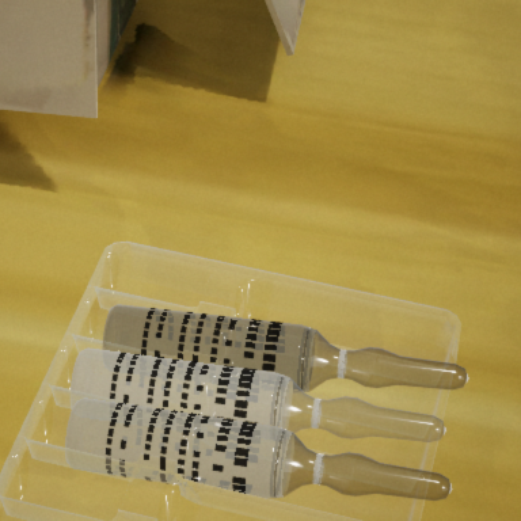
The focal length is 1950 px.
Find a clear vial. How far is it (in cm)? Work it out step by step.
Location: (202, 460)
Edge pixels: (70, 415), (438, 500)
Size in the image = √((438 - 70)² + (500 - 415)²) = 378 px
Actual size ≈ 9.1 cm
Distance from the camera = focal length × actual size / size in the image = 1950 × 9.1 / 378 = 46.9 cm
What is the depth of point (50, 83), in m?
0.553
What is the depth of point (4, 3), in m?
0.551
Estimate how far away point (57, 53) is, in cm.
55.1
